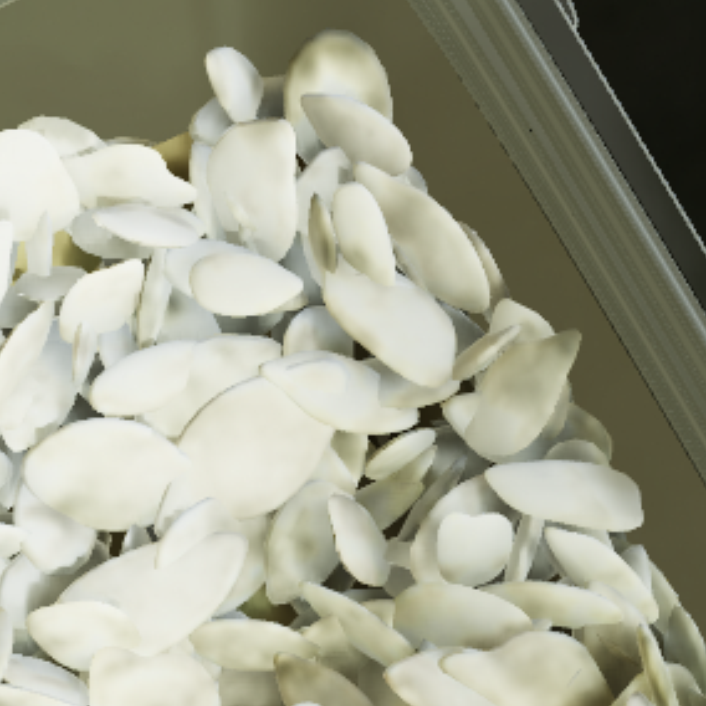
Relative to the camera, the spot at (162, 677) sits at a depth of 826 millimetres.
The camera is separated from the spot at (98, 674) by 823 millimetres.
The distance from the camera to the spot at (550, 622) is 823 millimetres.
In camera coordinates, the spot at (403, 443) has a depth of 833 millimetres.
Measured point to point, the spot at (495, 518) and the spot at (403, 443) are 21 millimetres apart.
From where the picture was taken, the spot at (495, 518) is about 819 millimetres away.
